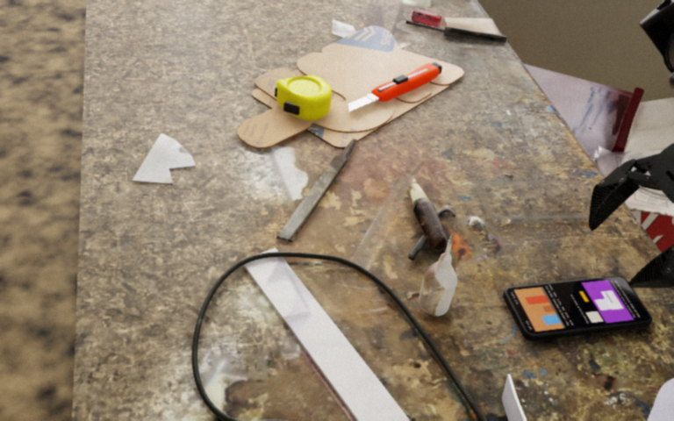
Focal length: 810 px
<question>How much extra depth does the yellow tape measure at 308,102 have over the glue bottle at 433,298? No need to be exact.</question>
<answer>27 cm</answer>
<question>quick q: the surface at 599,189 farther from cam than the notched white offcut at 168,159?</question>
<answer>no</answer>
<question>Checking: how far is the notched white offcut at 168,159 from the black smartphone at 587,300? No need to be exact.</question>
<answer>60 cm</answer>
